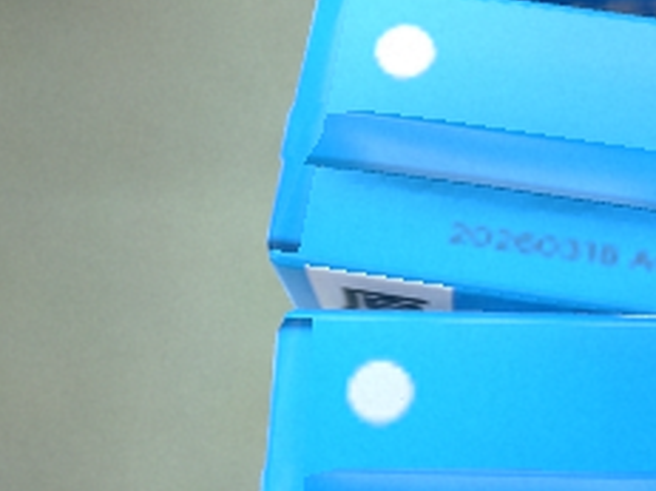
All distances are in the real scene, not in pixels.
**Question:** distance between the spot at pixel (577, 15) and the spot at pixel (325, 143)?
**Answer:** About 3.6 cm

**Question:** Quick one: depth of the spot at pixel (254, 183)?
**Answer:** About 27.3 cm

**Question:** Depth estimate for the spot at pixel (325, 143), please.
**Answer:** About 15.8 cm

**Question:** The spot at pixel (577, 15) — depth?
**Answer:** About 16.0 cm

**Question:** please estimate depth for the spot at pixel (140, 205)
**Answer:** About 27.4 cm

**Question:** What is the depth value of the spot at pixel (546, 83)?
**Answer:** About 15.8 cm

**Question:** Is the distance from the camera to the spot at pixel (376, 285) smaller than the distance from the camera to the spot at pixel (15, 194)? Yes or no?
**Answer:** Yes

